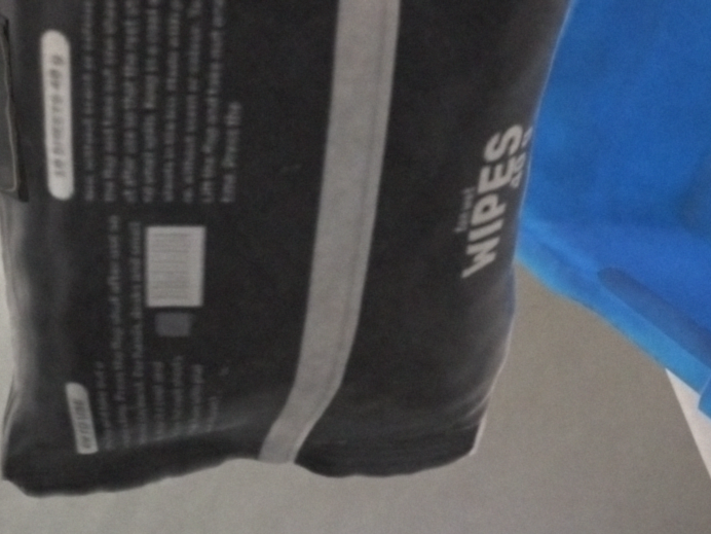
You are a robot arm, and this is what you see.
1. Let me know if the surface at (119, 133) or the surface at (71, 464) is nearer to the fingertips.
the surface at (119, 133)
